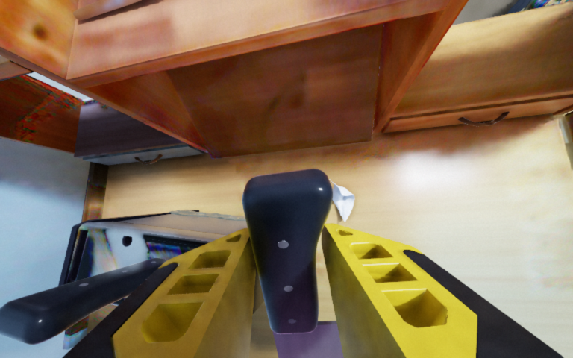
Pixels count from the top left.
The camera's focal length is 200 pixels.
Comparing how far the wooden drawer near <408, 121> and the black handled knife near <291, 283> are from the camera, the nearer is the black handled knife.
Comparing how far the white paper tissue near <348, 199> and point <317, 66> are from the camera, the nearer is point <317, 66>.
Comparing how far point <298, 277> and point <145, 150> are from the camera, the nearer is point <298, 277>.
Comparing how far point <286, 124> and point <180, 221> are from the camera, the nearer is point <180, 221>.
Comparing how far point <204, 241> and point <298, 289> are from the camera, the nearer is point <298, 289>.
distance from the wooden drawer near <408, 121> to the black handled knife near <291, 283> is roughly 35 cm
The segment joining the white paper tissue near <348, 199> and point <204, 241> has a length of 26 cm.
